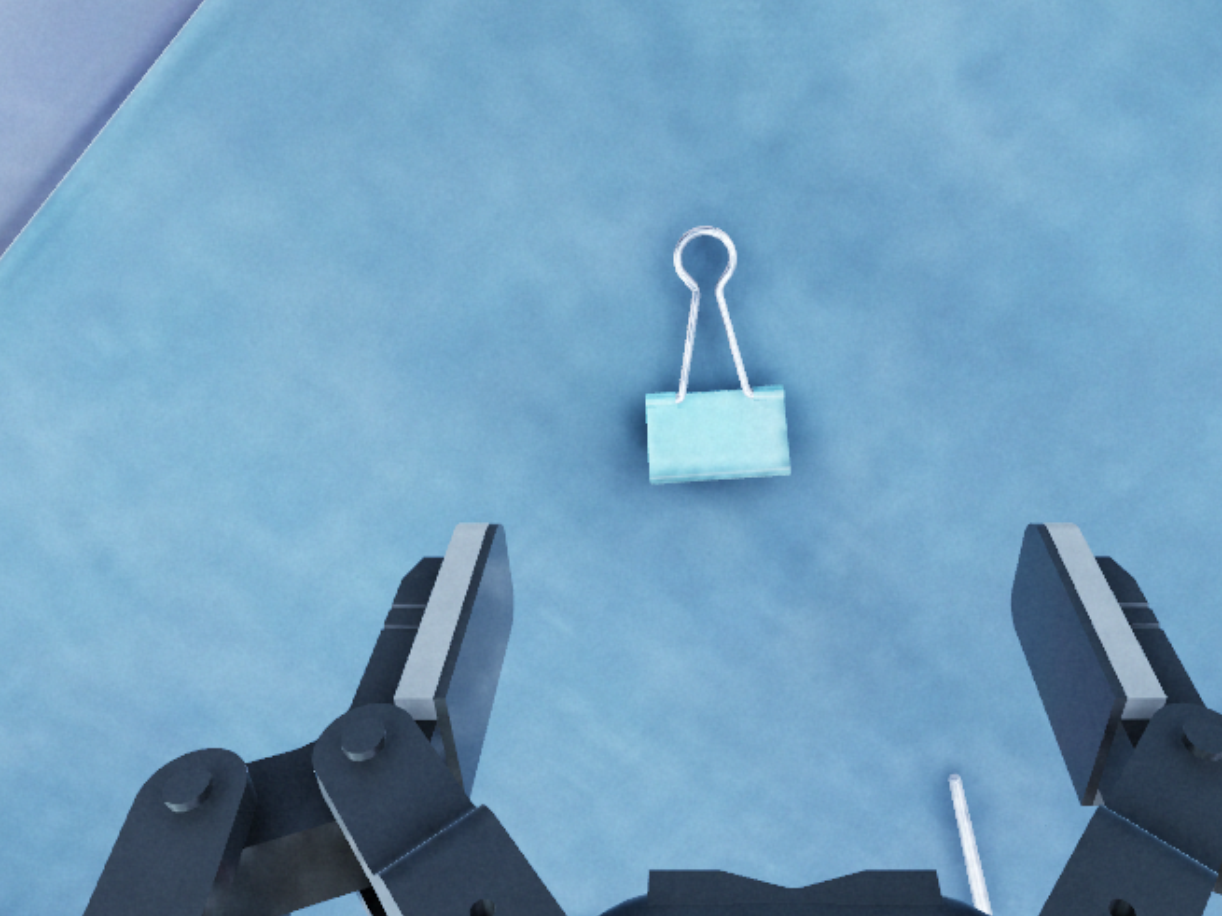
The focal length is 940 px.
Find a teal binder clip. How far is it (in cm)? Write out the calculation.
Location: (728, 424)
Edge pixels: (703, 226), (720, 479)
Size in pixels = sqrt((720 - 703)^2 + (479 - 226)^2) = 254 px
Real size ≈ 5.4 cm
Distance = focal length * real size / size in pixels = 940 * 5.4 / 254 = 20.0 cm
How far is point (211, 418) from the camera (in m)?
0.209
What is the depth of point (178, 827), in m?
0.103
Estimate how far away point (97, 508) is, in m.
0.215
